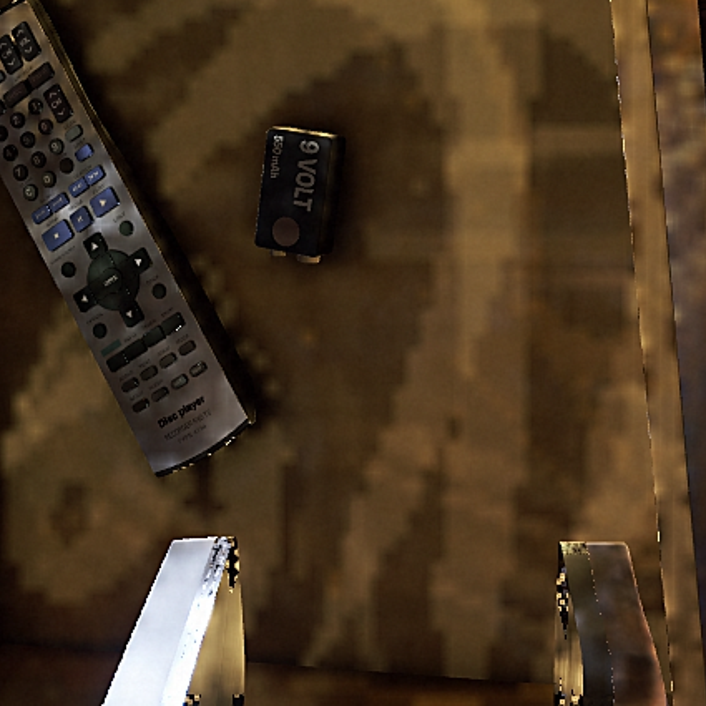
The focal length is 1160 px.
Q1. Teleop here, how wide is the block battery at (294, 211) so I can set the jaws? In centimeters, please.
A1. 2.9 centimeters

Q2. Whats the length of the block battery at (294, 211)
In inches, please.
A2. 1.8 inches

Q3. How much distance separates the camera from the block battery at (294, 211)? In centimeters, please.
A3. 42.6 centimeters

